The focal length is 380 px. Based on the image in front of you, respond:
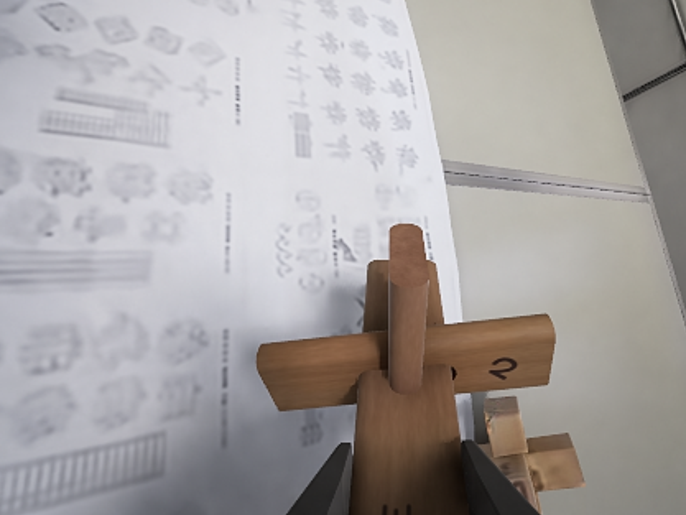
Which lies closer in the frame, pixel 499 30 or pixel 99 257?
pixel 99 257

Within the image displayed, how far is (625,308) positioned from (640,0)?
0.580 metres

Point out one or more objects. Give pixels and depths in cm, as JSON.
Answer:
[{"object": "wooden burr stick", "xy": [423, 438], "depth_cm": 10.1}]

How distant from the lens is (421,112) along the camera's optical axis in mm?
277

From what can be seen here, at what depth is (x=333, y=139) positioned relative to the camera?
241 mm

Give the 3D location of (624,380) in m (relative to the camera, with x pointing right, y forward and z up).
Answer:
(0.256, 0.316, -0.109)

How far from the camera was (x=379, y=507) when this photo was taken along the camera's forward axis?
9.2 centimetres

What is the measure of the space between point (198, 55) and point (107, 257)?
119 millimetres

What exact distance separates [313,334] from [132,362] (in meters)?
0.080

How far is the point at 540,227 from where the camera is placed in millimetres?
310

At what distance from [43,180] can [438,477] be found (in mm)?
193

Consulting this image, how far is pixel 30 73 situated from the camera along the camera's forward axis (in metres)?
0.186

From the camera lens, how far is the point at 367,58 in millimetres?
266

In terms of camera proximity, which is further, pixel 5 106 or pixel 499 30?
pixel 499 30

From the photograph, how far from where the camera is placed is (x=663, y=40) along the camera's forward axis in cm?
51.1

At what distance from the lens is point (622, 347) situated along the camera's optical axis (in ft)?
1.065

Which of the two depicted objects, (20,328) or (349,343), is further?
(20,328)

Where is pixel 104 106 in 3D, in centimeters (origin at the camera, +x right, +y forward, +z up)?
(-11.0, 19.4, 7.4)
